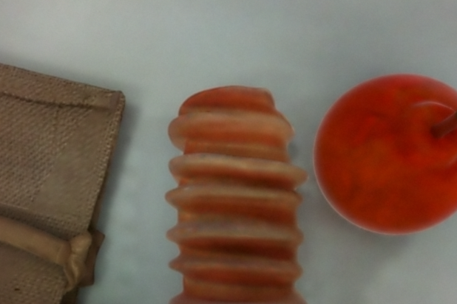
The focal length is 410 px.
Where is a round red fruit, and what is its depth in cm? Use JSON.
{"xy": [424, 145], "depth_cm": 17.3}
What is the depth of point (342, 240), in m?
0.247
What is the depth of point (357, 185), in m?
0.194
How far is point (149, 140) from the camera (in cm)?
25.6
